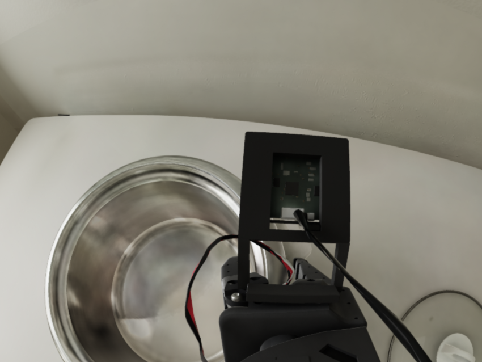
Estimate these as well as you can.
Q1. How far do I shift left or right to line up with the spot at (423,125) in mm?
A1. 275 mm to the right

Q2. Estimate the sideways and vertical offset of the spot at (218,109) from the gripper's line of sight. Answer in mm.
A2. 117 mm to the left, 158 mm up

Q3. How far does the camera sit from the spot at (423,125) in mm?
A3. about 439 mm

Q4. Determine the vertical component, in the gripper camera image, of the spot at (423,125)'s offset from the gripper's pointing line. Answer in mm.
A4. 132 mm up

Q5. Moving forward 170 mm along where it's aimed, does the hand stay short of the spot at (218,109)? Answer yes or no.
A5. yes

